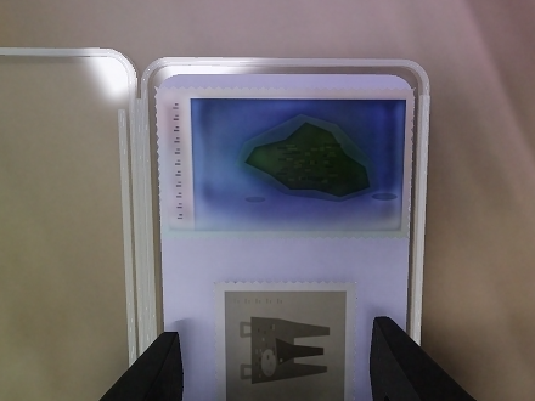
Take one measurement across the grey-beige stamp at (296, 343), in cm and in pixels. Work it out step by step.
Physical size ≈ 2.9 cm
Edges: (215, 343), (354, 343)
Apparent size = 354 - 215 = 139 px
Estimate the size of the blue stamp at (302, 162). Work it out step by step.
Physical size ≈ 5.0 cm
Edges: (159, 162), (410, 162)
Apparent size = 410 - 159 = 251 px
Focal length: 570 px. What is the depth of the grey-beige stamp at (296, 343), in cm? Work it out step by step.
Depth = focal length * physical size / apparent size = 570 * 2.9 / 139 = 11.9 cm
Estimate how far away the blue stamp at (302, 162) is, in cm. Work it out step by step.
Depth = focal length * physical size / apparent size = 570 * 5.0 / 251 = 11.4 cm
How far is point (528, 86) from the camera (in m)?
0.119
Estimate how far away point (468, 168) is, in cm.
12.1
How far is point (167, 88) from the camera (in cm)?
11.0
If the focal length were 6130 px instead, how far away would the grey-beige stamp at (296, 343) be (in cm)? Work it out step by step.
Depth = focal length * physical size / apparent size = 6130 * 2.9 / 139 = 127.9 cm
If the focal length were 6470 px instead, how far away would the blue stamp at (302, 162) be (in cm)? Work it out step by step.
Depth = focal length * physical size / apparent size = 6470 * 5.0 / 251 = 128.9 cm
